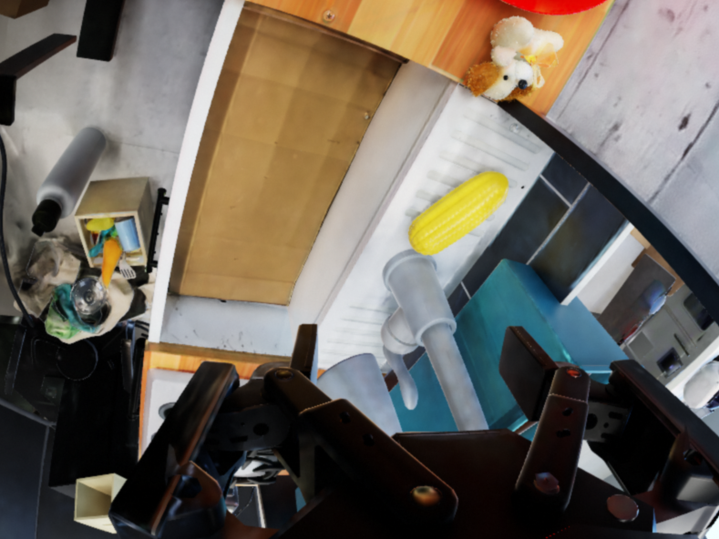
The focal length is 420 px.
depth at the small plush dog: 211 mm
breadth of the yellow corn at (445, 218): 34 mm
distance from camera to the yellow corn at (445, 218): 303 mm
